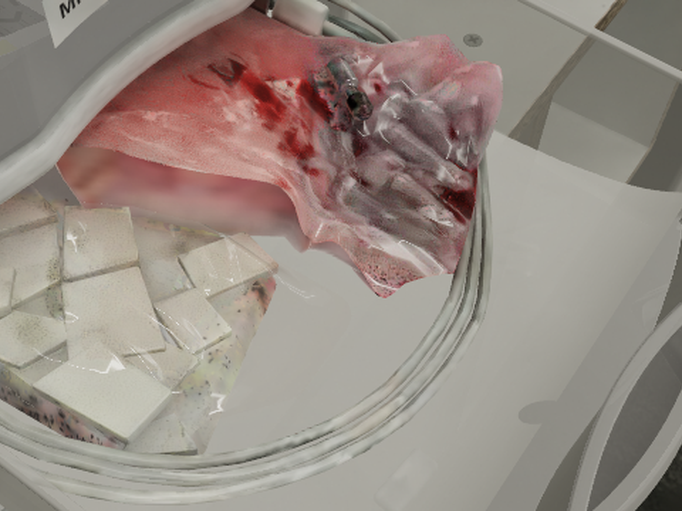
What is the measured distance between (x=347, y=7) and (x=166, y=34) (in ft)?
0.23

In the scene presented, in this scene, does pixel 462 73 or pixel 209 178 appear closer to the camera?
pixel 209 178

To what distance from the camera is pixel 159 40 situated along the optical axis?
0.20 metres

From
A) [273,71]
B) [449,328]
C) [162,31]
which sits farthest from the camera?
[273,71]

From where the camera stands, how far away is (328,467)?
20.1 centimetres

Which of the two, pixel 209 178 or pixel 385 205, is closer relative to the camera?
pixel 209 178

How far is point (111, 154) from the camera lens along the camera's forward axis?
8.00 inches

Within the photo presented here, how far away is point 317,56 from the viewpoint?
25.0 centimetres

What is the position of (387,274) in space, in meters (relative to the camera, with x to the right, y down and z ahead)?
(0.010, 0.004, 0.228)

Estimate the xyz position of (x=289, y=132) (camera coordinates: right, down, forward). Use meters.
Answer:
(-0.012, -0.028, 0.233)

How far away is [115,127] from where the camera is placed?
0.677ft

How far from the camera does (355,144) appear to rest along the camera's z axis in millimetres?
244

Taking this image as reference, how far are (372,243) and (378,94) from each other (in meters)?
0.04

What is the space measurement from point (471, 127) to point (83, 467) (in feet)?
0.39

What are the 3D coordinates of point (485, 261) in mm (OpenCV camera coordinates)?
(33, 1, 234)

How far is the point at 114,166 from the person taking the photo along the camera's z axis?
20.7 centimetres

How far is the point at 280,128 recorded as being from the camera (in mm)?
232

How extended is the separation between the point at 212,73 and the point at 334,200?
0.130ft

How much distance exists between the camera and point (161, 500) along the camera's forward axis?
19.2 centimetres

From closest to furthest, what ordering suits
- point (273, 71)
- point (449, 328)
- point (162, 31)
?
point (162, 31), point (449, 328), point (273, 71)

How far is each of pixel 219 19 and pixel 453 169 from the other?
0.07m

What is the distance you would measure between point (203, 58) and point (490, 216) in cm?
7.7

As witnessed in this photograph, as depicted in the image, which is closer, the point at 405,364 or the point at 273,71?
the point at 405,364
